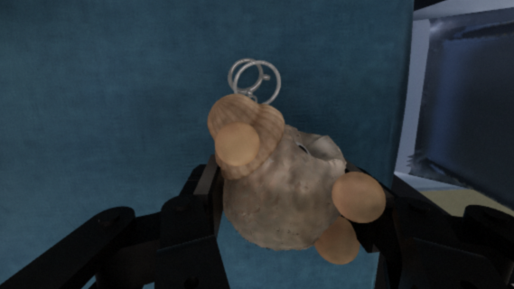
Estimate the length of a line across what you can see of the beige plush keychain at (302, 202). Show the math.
True span ≈ 7.8 cm
Edge pixels: (215, 103), (353, 259)
Span in pixels = √((353 - 215)² + (259 - 103)²) = 208 px
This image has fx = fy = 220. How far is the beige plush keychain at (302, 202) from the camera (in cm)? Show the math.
Distance from the camera = focal length × true span / span in pixels = 220 × 7.8 / 208 = 8.2 cm
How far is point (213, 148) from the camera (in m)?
0.190
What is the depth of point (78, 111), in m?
0.181
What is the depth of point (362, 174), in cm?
7.4
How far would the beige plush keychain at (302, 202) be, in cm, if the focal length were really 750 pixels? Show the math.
Distance from the camera = focal length × true span / span in pixels = 750 × 7.8 / 208 = 28.1 cm
